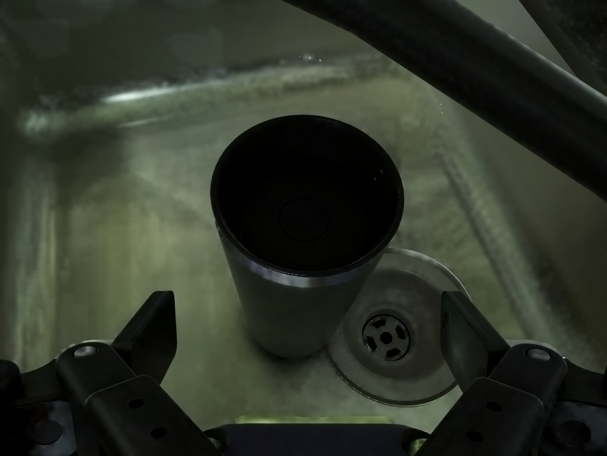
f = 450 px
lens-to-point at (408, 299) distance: 38 cm
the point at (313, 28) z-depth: 41 cm
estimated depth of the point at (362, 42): 43 cm
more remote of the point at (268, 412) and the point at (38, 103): the point at (38, 103)
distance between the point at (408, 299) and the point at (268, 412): 15 cm
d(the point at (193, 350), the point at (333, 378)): 10 cm
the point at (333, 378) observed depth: 32 cm
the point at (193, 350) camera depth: 32 cm
